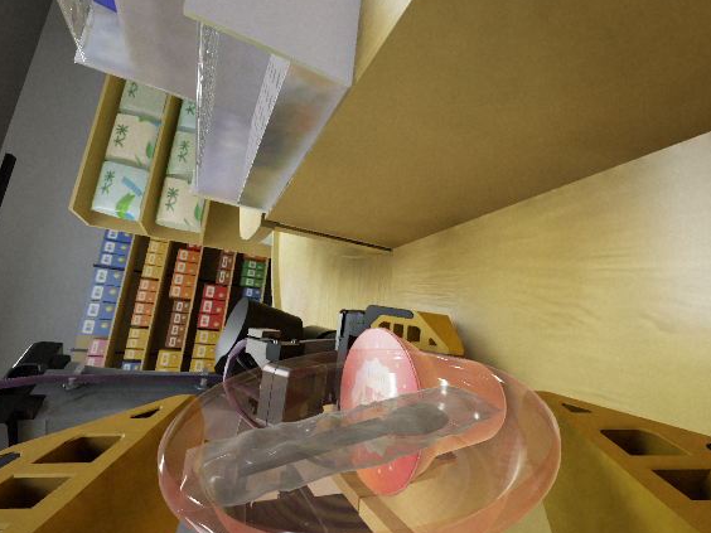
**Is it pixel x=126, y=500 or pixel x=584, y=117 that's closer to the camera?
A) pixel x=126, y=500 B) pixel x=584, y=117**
A)

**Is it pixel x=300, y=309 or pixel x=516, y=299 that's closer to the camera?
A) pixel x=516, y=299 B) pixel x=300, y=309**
A)

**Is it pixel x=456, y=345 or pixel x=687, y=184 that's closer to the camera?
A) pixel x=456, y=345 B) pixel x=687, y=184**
B)

